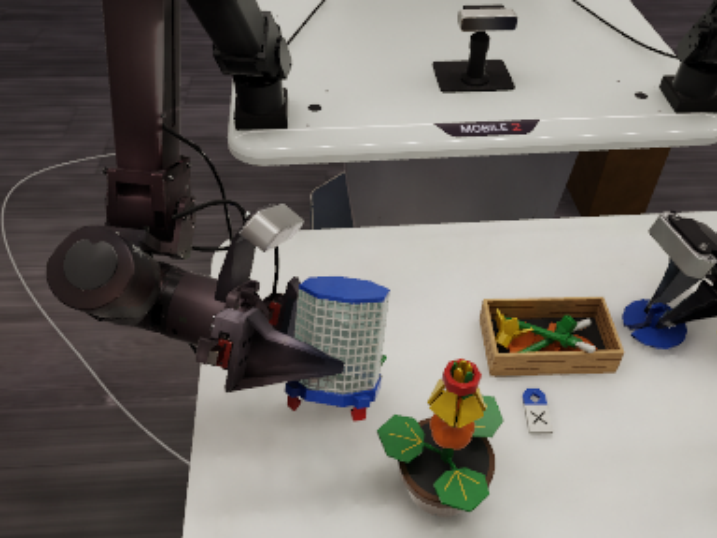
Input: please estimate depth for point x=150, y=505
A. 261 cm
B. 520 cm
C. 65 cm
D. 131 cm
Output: D.
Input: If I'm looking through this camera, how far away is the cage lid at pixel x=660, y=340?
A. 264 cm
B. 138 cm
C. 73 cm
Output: C.
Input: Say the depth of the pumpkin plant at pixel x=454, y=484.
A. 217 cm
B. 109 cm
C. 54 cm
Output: C.
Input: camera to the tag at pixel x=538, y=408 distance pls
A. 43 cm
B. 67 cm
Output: B.
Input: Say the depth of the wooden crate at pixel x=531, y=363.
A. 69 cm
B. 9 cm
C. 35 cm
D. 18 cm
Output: A.
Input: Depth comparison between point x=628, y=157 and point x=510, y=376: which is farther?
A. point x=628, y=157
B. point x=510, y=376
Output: A.
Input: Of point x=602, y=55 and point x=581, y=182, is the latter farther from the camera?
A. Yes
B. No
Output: A.
